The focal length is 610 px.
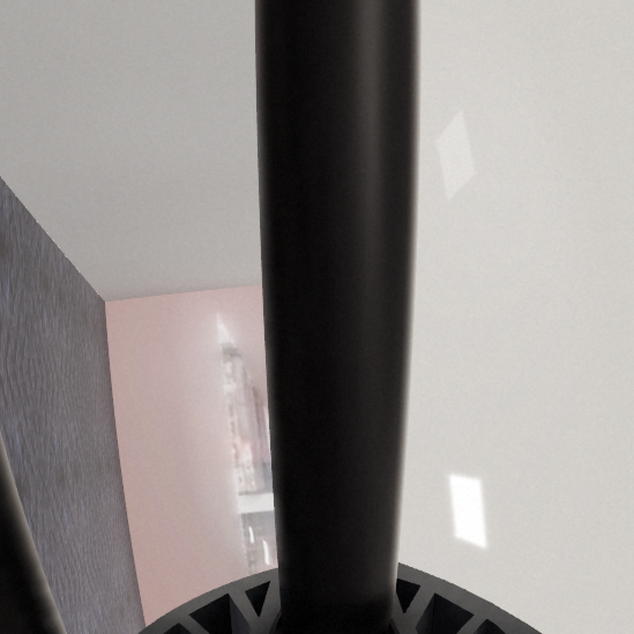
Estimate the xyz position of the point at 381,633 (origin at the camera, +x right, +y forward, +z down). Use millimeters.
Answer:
(9, 77, 44)

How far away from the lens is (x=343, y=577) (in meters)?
0.070

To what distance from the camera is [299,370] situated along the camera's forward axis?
0.063 metres

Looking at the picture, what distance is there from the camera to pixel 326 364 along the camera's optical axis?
0.061 metres

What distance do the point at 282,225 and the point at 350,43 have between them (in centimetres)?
1.9

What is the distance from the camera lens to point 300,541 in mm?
70

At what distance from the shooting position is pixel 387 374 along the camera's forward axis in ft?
0.208

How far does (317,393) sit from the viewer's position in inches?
2.46

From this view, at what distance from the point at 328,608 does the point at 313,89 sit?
0.199 ft

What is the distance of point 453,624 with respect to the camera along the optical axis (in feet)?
0.279

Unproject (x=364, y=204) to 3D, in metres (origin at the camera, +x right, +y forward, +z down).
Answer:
(0.004, 0.056, -0.010)

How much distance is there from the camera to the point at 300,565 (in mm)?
71

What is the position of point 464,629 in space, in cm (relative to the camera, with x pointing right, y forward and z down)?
(2.1, 7.5, 4.3)

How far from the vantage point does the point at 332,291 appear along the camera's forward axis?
59 mm
